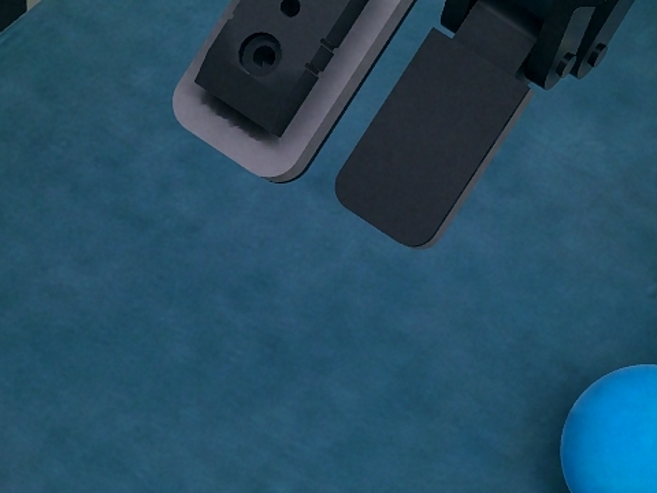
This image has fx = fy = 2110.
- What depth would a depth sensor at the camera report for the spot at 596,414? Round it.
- Approximately 23 in.
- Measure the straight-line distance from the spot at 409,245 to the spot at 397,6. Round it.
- Approximately 4 in.
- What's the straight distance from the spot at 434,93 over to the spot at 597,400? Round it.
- Approximately 9 in.
